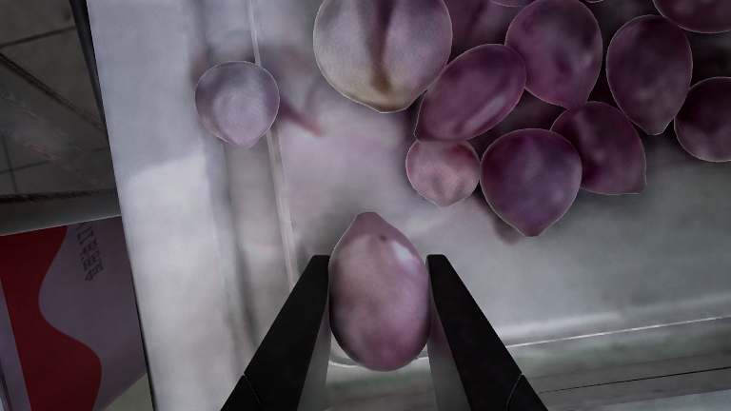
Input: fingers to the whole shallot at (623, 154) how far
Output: roughly 7.2 centimetres
